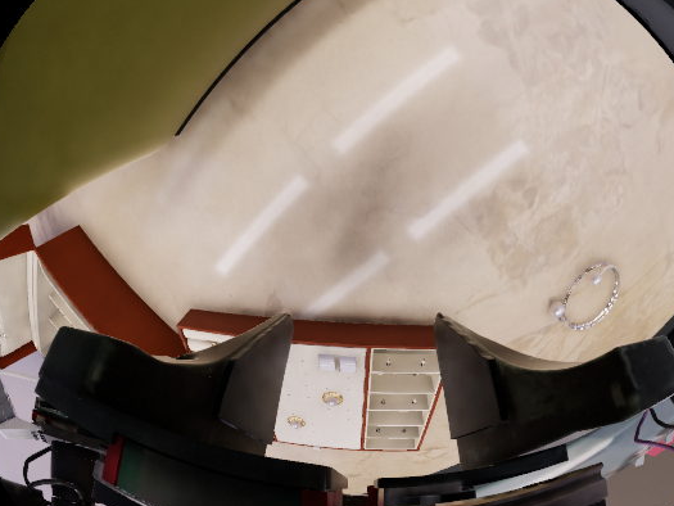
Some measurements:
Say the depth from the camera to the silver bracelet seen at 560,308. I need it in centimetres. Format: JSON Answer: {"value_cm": 16.6}
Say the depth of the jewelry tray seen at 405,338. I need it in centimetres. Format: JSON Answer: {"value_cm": 18.6}
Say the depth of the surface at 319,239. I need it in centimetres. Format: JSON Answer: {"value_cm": 18.2}
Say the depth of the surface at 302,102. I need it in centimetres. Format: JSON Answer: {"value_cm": 14.9}
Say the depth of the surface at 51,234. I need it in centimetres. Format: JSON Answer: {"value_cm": 21.6}
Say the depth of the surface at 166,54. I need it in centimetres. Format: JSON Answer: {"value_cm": 8.0}
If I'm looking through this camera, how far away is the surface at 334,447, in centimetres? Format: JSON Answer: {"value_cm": 24.3}
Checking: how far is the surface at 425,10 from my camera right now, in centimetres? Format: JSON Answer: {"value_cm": 11.8}
